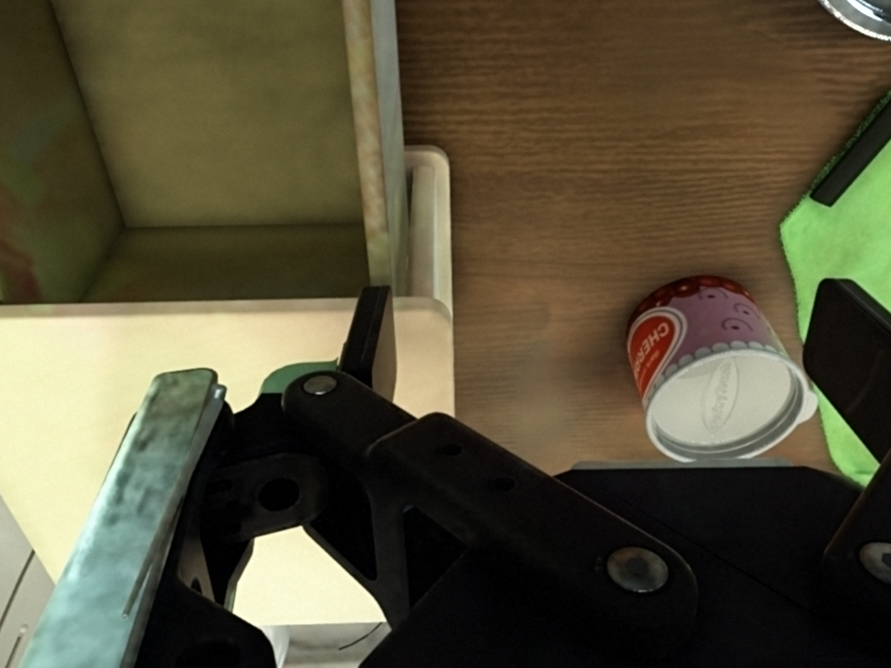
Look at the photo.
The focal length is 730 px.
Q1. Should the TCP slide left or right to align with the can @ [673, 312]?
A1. right

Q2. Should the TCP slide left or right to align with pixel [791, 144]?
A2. right

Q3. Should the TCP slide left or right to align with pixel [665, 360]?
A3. right

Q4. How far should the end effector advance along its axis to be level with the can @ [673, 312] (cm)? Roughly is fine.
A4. 12 centimeters

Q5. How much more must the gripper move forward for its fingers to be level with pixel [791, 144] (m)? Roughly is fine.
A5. 0.13 meters

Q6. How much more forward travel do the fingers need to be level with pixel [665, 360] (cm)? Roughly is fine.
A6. 10 centimeters

